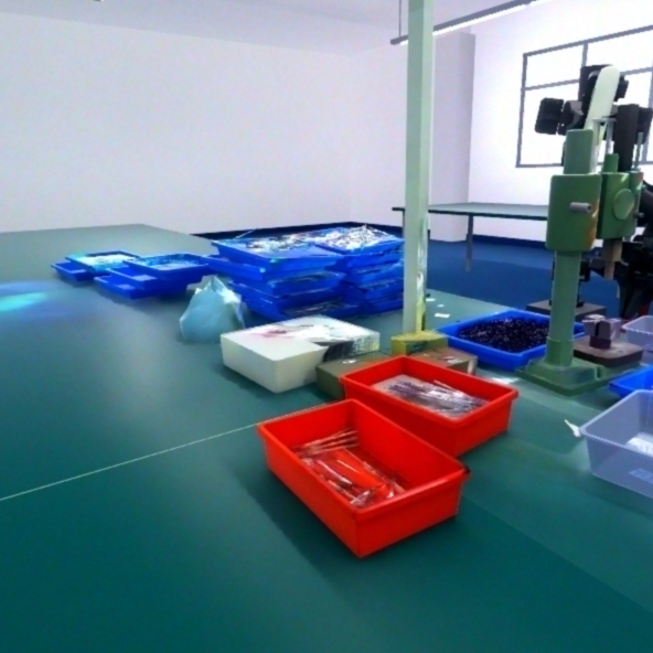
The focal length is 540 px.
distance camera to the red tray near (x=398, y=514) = 0.508 m
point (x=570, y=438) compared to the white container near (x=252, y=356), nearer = Point (x=570, y=438)
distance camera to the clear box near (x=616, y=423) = 0.671 m
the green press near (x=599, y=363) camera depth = 0.893 m
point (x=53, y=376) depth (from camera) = 0.976 m
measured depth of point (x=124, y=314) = 1.401 m
